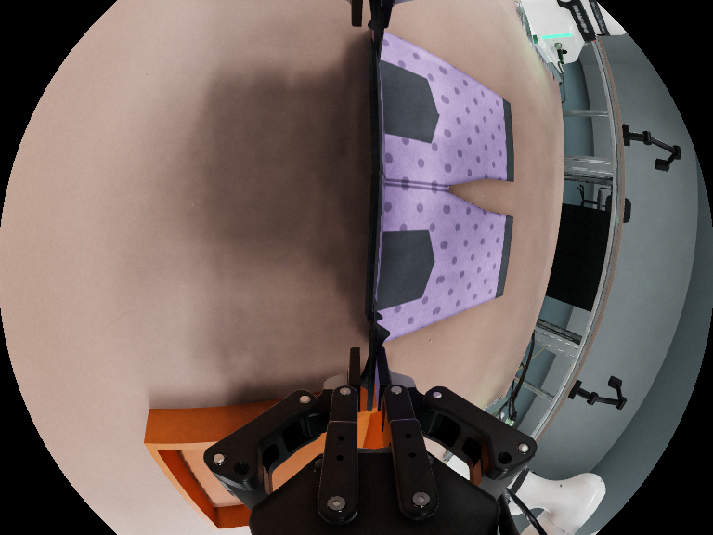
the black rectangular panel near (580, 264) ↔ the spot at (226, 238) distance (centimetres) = 191
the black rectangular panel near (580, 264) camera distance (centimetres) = 119
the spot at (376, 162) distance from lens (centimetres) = 11
